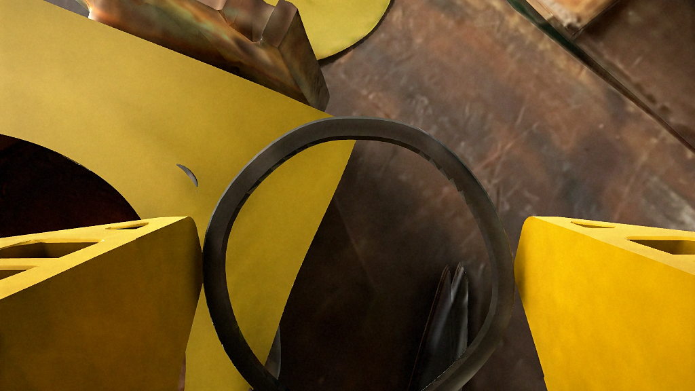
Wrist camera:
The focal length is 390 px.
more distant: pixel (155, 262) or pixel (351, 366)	pixel (351, 366)
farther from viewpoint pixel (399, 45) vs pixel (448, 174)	pixel (399, 45)
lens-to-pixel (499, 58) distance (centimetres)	25.7
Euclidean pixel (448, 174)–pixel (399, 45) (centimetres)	20.4
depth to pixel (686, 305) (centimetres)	3.9
